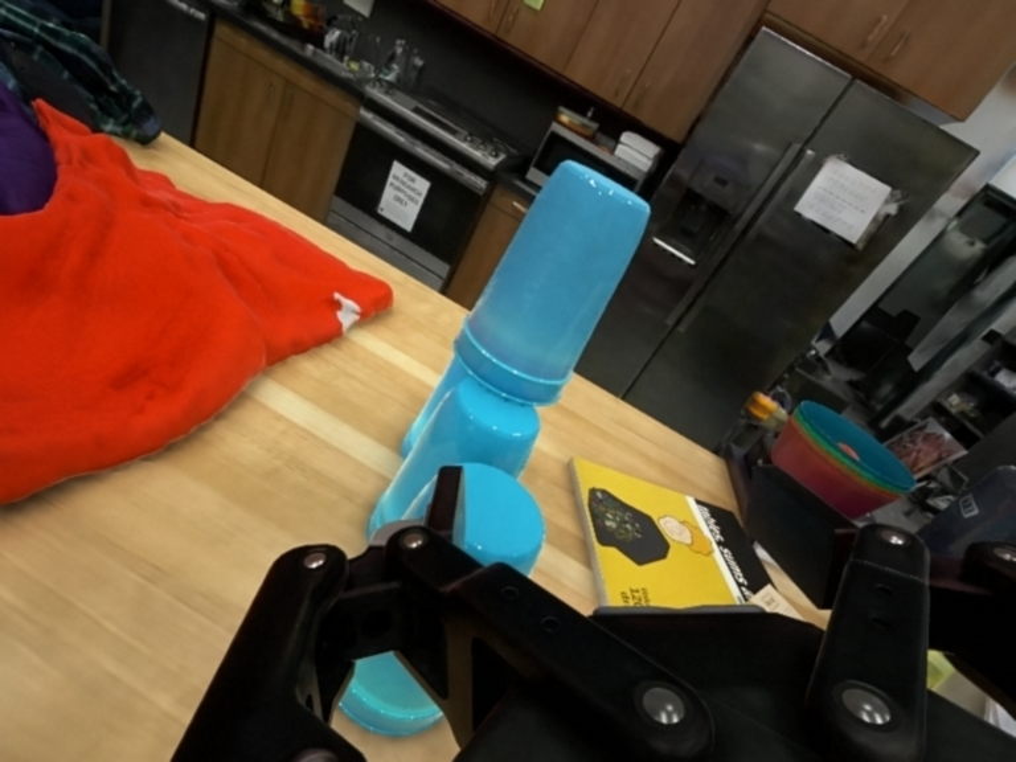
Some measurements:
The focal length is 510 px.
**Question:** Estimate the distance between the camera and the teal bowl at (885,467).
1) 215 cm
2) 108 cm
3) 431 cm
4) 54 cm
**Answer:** 4

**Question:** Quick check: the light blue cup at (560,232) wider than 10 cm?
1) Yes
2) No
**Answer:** 2

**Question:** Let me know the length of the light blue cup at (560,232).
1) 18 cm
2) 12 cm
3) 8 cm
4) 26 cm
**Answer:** 2

